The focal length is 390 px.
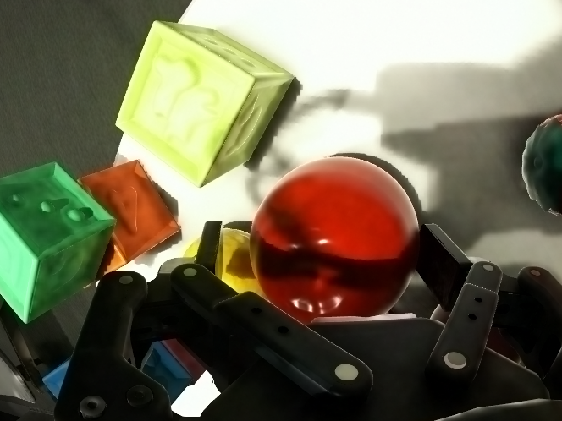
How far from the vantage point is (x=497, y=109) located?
158 mm

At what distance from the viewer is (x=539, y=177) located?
133 mm

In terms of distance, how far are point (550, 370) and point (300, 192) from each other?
106 millimetres

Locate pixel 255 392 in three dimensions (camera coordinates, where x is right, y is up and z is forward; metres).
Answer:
(-0.005, -0.038, 0.075)

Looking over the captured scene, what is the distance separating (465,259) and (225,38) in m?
0.154

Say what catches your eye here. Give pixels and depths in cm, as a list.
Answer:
- light green block (180, 117): 15.3 cm

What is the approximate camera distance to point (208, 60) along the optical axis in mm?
142

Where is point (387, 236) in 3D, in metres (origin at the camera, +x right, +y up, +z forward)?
(0.038, -0.010, 0.136)

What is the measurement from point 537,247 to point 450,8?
12.7cm

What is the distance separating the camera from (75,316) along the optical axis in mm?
1642

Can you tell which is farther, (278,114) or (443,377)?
(278,114)

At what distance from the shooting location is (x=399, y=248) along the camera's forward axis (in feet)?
0.455

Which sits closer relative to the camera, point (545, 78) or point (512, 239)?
point (545, 78)

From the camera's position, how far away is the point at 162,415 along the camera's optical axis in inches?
2.58

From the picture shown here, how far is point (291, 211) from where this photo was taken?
14.1 cm

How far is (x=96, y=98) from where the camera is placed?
3.747ft

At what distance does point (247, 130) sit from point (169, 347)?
0.447ft

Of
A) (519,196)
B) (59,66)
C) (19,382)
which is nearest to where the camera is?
(519,196)
